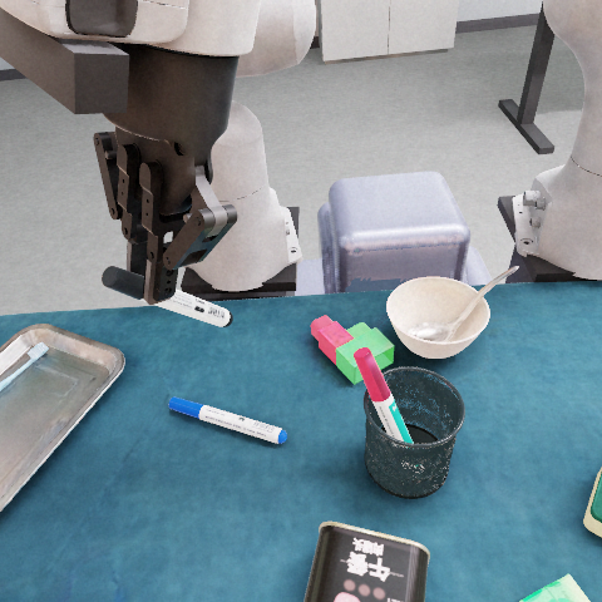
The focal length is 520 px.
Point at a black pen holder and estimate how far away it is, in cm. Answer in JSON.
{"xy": [439, 452], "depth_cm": 45.6}
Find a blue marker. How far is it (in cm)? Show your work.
Location: (270, 434)
Endpoints: (199, 411), (287, 438)
Size in the image = sqrt((287 - 199)^2 + (438 - 411)^2) = 92 px
Actual size ≈ 10.6 cm
Depth = focal length * actual size / size in the image = 520 * 10.6 / 92 = 59.9 cm
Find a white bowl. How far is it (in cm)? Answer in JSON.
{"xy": [424, 291], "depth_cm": 66.5}
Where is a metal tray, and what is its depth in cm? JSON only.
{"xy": [18, 419], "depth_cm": 62.4}
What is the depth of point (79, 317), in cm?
75.4
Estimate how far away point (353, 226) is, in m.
0.806
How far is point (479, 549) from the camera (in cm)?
46.3
